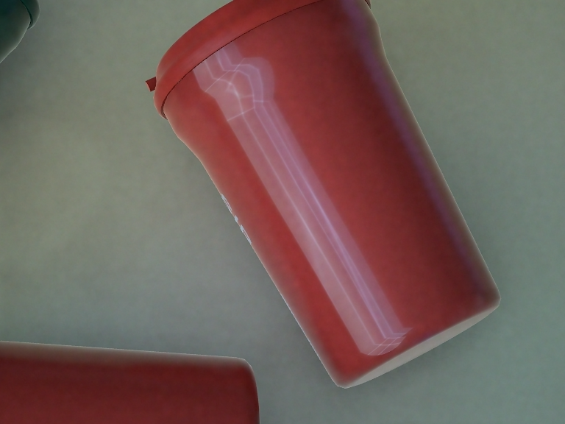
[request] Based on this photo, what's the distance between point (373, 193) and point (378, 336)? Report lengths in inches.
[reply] Around 2 inches.
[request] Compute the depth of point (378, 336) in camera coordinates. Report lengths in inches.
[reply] Around 21 inches.
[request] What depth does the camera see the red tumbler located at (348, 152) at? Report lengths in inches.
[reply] Around 21 inches.
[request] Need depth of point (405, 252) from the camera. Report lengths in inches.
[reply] Around 21 inches.
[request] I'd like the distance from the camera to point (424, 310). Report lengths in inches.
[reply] Around 21 inches.
